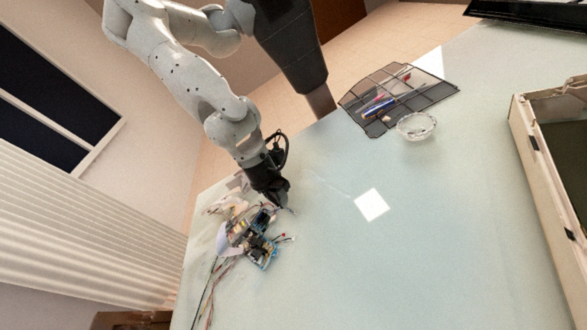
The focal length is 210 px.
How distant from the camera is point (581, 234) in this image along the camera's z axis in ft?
0.840

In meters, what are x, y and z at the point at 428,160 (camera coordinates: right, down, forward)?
(0.318, -0.010, 0.501)

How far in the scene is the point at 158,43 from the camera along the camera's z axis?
40.2cm

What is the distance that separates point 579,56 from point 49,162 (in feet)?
8.432

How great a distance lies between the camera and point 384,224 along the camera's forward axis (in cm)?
45.7

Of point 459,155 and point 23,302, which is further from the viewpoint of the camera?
point 23,302

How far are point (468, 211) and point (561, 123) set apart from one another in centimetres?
24.9

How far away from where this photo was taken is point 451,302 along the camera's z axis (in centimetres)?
33.3

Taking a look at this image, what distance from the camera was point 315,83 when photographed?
2.727 ft

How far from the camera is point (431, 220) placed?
0.419m

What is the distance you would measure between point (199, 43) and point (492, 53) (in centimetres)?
84.6

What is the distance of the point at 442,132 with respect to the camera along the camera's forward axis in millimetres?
530

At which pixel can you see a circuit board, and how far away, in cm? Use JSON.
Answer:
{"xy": [262, 254], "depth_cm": 52.5}

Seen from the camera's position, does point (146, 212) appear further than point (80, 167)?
Yes

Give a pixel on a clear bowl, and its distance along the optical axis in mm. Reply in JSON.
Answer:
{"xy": [423, 121], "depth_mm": 562}

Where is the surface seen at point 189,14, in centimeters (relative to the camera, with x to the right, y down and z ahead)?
(-26.6, -38.5, 54.5)

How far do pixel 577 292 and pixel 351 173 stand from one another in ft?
1.313

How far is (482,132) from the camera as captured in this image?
480mm

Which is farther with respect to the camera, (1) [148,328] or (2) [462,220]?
(1) [148,328]
